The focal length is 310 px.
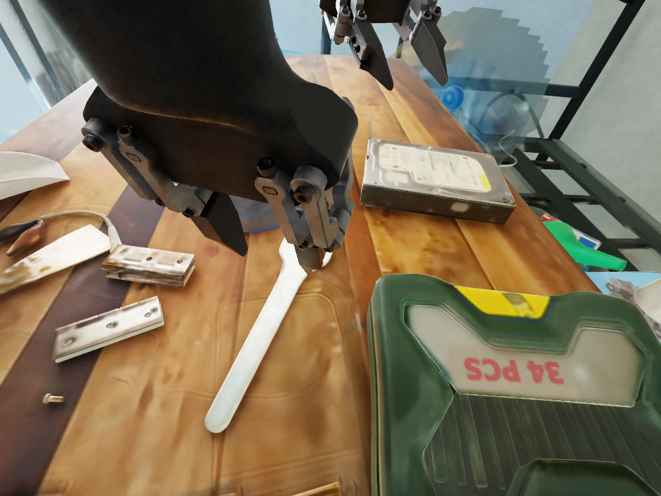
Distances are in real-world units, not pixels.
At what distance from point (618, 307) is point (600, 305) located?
1.1cm

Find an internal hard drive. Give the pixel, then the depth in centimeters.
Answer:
(408, 172), 33.0 centimeters

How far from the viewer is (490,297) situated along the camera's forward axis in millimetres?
205

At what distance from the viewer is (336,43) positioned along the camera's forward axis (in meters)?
0.26

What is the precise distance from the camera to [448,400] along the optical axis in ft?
0.52

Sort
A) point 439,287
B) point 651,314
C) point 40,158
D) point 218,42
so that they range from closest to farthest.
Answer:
point 218,42, point 439,287, point 40,158, point 651,314

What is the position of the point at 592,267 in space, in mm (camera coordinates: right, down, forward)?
(693, 51, 854)

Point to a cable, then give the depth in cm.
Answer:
(5, 232), 25.4 cm

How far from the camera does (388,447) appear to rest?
0.14 m

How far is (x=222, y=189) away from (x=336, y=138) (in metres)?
0.05

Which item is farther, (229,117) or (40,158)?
(40,158)

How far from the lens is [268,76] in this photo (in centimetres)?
8.1

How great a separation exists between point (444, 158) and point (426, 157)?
21mm

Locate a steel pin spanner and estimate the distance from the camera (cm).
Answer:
(233, 379), 19.1 cm

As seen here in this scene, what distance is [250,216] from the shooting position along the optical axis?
28.5 centimetres

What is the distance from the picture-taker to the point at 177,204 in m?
0.14

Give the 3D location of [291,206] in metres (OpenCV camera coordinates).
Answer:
(-0.014, -0.015, 0.111)

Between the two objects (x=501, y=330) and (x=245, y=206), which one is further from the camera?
(x=245, y=206)

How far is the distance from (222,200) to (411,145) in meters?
0.28

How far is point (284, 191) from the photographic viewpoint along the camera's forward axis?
97 millimetres
